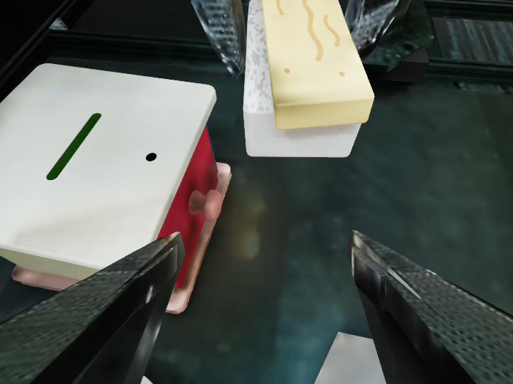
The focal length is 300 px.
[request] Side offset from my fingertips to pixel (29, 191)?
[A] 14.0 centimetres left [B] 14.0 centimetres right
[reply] [A]
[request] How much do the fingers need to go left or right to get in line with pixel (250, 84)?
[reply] 0.4 centimetres left
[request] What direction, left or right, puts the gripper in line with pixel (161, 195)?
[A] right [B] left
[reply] [B]
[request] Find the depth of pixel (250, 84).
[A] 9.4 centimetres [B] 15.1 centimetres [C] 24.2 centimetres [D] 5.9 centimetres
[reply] [A]
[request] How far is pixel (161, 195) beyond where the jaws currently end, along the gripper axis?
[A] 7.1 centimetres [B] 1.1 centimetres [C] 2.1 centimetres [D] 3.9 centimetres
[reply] [A]
